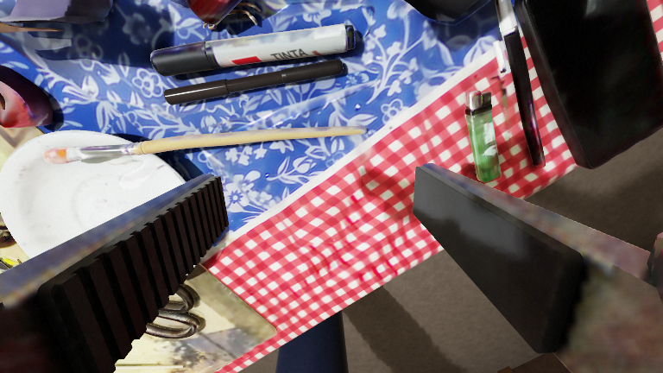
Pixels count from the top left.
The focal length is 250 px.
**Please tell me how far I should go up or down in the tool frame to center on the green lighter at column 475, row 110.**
32 mm up

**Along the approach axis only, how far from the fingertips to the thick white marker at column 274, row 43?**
92 mm

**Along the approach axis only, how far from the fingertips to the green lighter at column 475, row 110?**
102 mm

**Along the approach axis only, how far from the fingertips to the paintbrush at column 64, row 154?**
80 mm

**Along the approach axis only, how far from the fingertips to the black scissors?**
113 mm

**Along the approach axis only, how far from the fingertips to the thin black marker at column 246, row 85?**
101 mm

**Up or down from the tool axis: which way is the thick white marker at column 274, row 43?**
up

